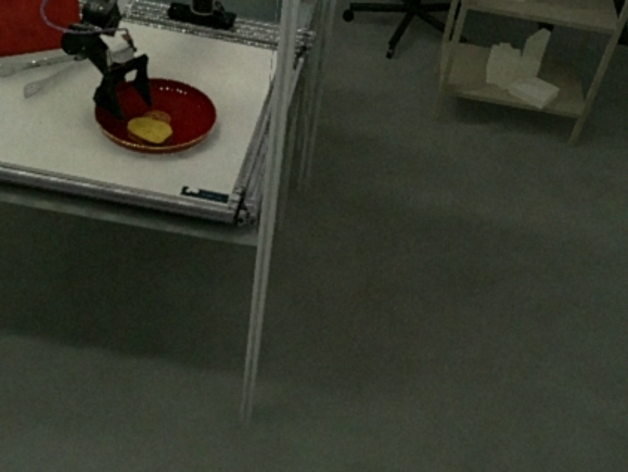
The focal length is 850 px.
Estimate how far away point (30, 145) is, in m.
2.021
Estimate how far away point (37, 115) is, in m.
2.105
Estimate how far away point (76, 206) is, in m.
2.003
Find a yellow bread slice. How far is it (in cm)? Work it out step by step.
Location: (157, 130)
Endpoints: (127, 131), (172, 131)
Size in pixels = 172 − 127 = 45 px
Physical size ≈ 10.6 cm
Distance from the camera = focal length × physical size / size in pixels = 850 × 10.6 / 45 = 200.2 cm
